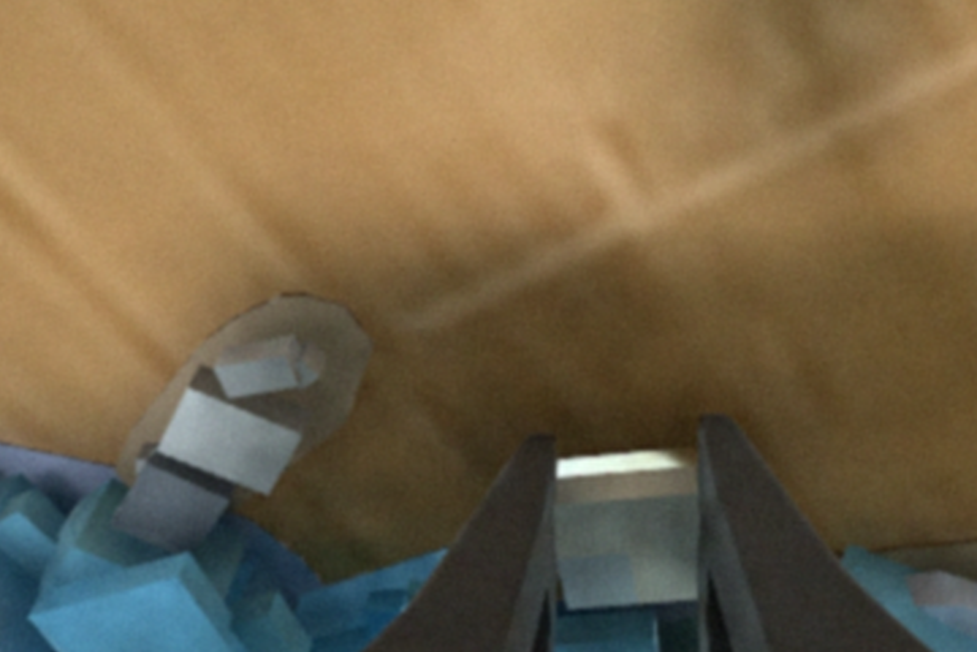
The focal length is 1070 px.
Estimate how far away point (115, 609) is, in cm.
10.7
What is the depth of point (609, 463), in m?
0.110
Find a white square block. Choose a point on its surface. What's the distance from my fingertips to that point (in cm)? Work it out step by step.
Where the fingertips would meet: at (628, 470), depth ≈ 11.2 cm
White square block: at (622, 514), depth ≈ 10.7 cm
Ahead = object depth - fingertip depth = 10.7 - 11.2 = -0.5 cm
Right of the fingertips ≈ -0.1 cm
Down from the fingertips ≈ 0.3 cm
Straight-line distance = √(ahead² + right² + down²) = √((-0.5)² + (-0.1)² + 0.3²) = 0.6 cm
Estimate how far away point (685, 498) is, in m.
0.106
